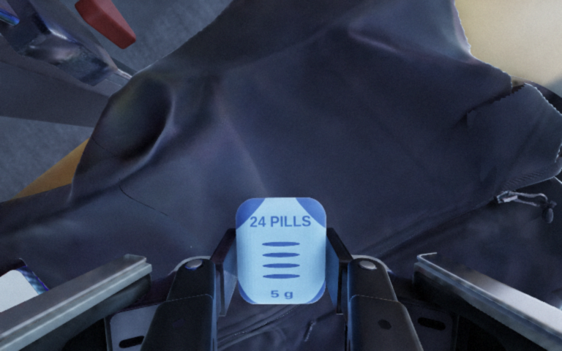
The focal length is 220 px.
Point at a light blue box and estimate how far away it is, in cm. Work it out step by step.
Location: (290, 250)
Opposite edges: (281, 197), (281, 304)
Size in the image = 304 − 197 = 107 px
True size ≈ 4.9 cm
Depth = focal length × true size ÷ size in the image = 220 × 4.9 ÷ 107 = 10.1 cm
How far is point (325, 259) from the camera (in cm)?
10.3
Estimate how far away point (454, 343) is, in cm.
6.1
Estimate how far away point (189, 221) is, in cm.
17.0
